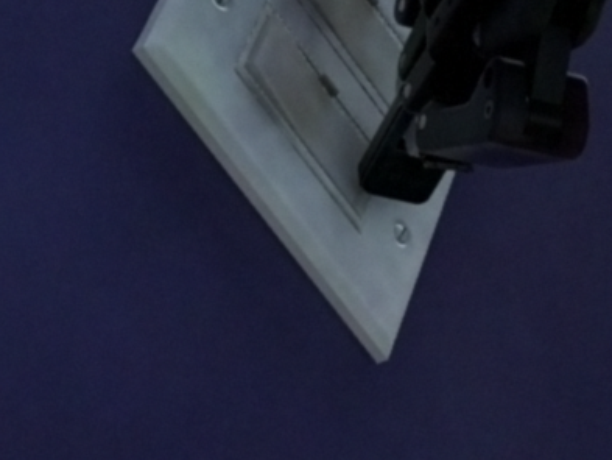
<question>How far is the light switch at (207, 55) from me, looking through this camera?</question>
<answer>75.0 centimetres</answer>
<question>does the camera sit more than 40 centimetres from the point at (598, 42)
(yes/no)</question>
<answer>yes</answer>
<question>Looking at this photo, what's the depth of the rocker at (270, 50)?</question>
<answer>77.0 centimetres</answer>
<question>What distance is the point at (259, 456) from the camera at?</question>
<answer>73.7 centimetres</answer>
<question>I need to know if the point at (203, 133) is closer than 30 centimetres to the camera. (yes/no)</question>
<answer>no</answer>
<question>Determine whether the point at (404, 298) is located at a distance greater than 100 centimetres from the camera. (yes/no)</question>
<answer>no</answer>
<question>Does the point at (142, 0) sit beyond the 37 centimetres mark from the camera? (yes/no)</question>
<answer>yes</answer>
